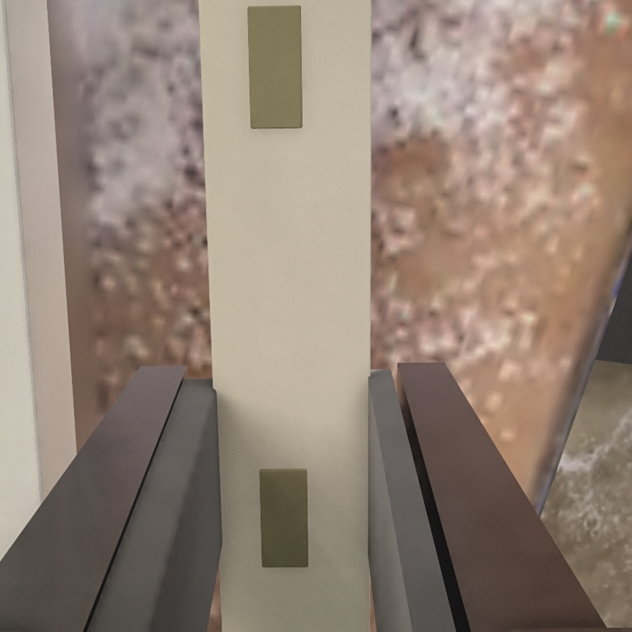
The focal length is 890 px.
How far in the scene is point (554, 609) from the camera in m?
0.044

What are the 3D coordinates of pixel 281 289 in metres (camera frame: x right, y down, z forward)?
(-0.003, -0.002, 0.071)

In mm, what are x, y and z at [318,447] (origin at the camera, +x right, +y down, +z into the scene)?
(0, 11, 75)

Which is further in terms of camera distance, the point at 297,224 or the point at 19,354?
the point at 19,354

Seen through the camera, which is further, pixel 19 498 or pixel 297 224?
pixel 19 498

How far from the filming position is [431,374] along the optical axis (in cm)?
7.5

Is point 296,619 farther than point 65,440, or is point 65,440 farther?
point 65,440

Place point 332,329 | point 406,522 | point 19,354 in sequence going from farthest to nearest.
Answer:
point 19,354
point 332,329
point 406,522

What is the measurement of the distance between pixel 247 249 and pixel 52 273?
46 millimetres

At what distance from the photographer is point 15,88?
0.094 metres

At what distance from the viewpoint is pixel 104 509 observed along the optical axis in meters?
0.053

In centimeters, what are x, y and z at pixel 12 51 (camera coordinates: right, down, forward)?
(-3.2, -2.8, 9.3)

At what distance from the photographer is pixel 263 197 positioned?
70mm

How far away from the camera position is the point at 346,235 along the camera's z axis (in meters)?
0.071

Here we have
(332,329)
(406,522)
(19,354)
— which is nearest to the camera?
(406,522)

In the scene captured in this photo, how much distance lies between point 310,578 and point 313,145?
37mm

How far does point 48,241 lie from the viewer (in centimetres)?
10.6

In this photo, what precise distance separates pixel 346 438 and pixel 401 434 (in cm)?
1.3

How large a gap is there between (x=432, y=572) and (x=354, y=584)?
33 millimetres

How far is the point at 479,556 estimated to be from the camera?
1.89 inches

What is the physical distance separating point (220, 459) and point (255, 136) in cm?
2.7

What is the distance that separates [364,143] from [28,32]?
0.050 meters

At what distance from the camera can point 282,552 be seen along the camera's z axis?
0.250 feet
